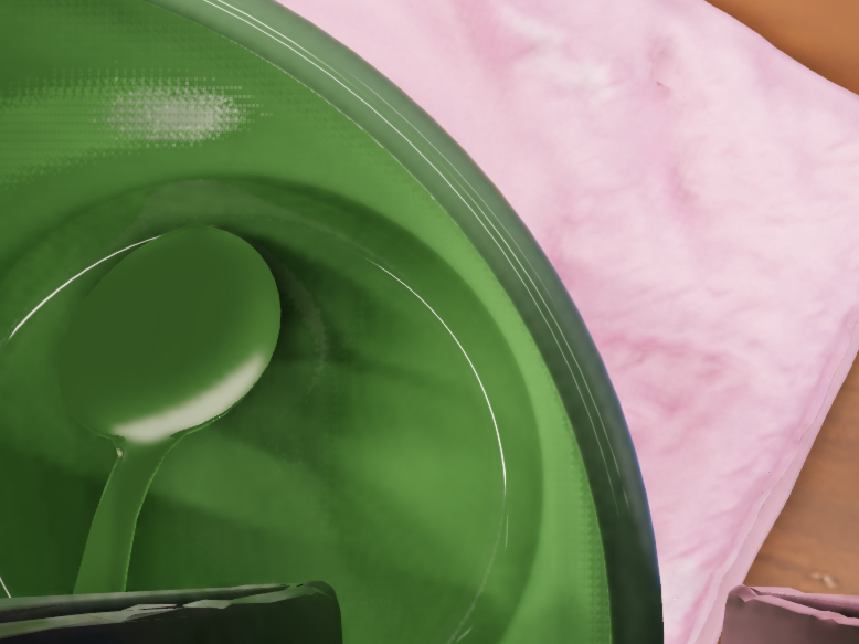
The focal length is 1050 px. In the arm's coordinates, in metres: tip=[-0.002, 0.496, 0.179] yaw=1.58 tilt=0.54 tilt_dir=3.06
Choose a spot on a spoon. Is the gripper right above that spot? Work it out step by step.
Spoon: at (155, 376)
Going straight down, the gripper lands at: (503, 461)
Offset right in the image ≈ -0.050 m
Offset up in the image ≈ 0.015 m
Image right, in the arm's axes = (cos(yaw), sin(yaw)) = (cos(1.58), sin(1.58)) = (-0.009, 1.000)
Image up, in the arm's axes = (-sin(yaw), cos(yaw)) = (-1.000, -0.009)
Move = offset right × image right + offset up × image up = -0.050 × (-0.009, 1.000) + 0.015 × (-1.000, -0.009) = (-0.015, -0.050) m
New position = tip + move = (-0.002, 0.496) + (-0.015, -0.050) = (-0.017, 0.446) m
Length of the move = √((-0.015)² + (-0.050)²) = 0.052 m
Lined up (within 0.02 m)? 0.052 ≥ 0.02, so no
